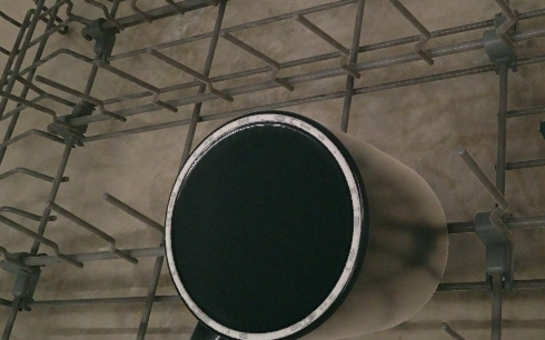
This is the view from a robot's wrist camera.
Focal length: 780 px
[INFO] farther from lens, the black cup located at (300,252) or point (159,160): Point (159,160)
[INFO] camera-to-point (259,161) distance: 28 cm
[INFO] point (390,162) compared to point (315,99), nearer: Point (390,162)
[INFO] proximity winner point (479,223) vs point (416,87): Point (479,223)
